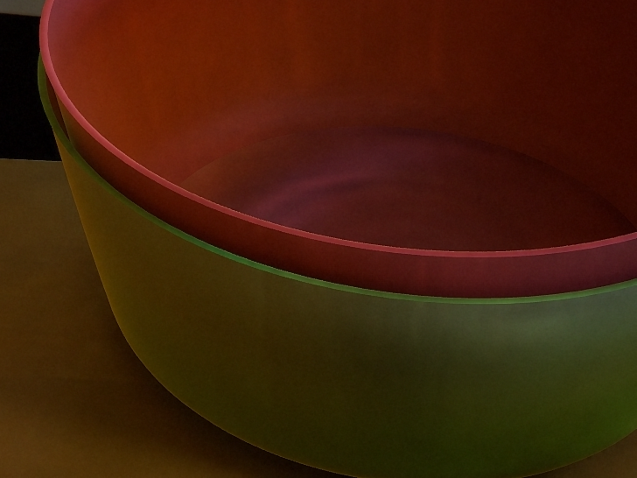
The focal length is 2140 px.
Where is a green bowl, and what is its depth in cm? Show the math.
Position in the image: (338, 403)
Edges: (82, 224), (630, 433)
Apparent size = √((630 − 82)² + (433 − 224)²) = 587 px
True size ≈ 8.9 cm
Distance = focal length × true size ÷ apparent size = 2140 × 8.9 ÷ 587 = 32.4 cm
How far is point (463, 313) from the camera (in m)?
0.292
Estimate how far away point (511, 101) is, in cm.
39.3
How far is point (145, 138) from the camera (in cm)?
37.5
